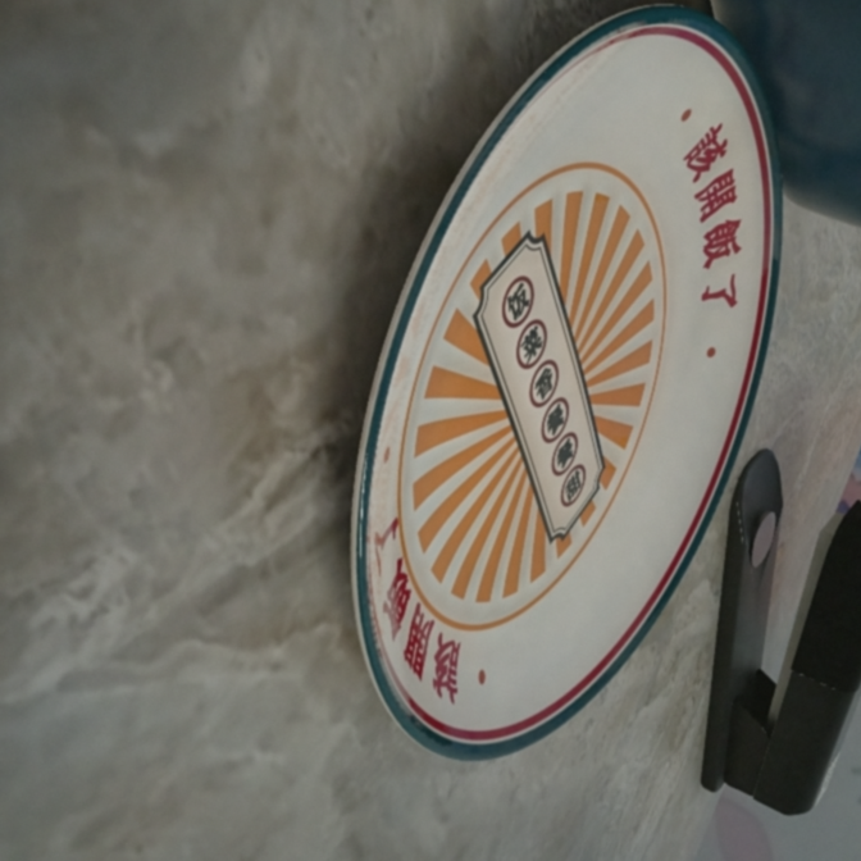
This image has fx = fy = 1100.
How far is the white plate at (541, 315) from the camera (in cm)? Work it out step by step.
Physical size ≈ 17.2 cm
Opposite edges: (442, 756), (691, 7)
Apparent size = √((691 - 442)² + (756 - 7)²) = 789 px
Depth = focal length · physical size / apparent size = 1100 · 17.2 / 789 = 24.0 cm
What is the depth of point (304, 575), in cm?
21.6
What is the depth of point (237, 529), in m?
0.197
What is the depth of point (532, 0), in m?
0.225
